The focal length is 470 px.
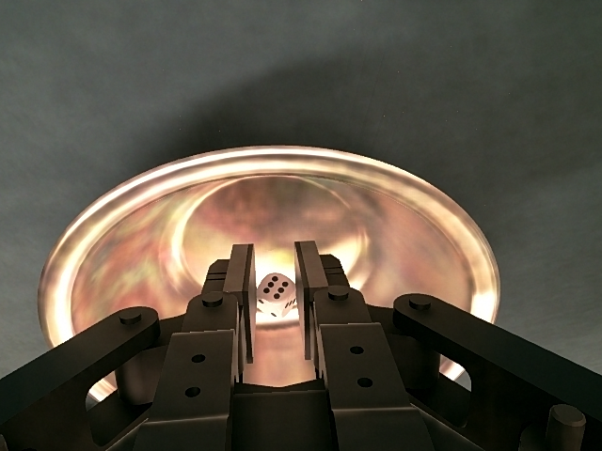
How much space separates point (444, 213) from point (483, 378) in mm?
42

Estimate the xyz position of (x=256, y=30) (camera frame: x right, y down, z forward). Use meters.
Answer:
(-0.012, -0.054, 0.129)

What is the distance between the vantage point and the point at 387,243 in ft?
0.56

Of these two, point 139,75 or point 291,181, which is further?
point 291,181

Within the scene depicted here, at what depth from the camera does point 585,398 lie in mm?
79

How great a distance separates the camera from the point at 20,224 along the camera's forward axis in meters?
0.17

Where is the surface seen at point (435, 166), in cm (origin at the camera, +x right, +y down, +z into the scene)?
(4.6, -2.0, 16.3)

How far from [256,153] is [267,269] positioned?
0.09m

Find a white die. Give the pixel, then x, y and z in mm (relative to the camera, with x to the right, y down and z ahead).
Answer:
(276, 302), at (-8, 25, 155)

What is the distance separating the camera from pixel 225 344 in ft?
0.29

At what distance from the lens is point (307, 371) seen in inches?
7.69

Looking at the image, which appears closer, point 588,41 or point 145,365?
point 145,365

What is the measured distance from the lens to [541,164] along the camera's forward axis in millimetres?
165

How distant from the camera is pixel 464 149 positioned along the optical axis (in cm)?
15.9

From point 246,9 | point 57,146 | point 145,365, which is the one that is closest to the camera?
point 145,365

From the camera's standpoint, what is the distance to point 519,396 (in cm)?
8.6

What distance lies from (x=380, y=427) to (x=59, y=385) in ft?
0.19

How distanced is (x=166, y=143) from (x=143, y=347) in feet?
0.23
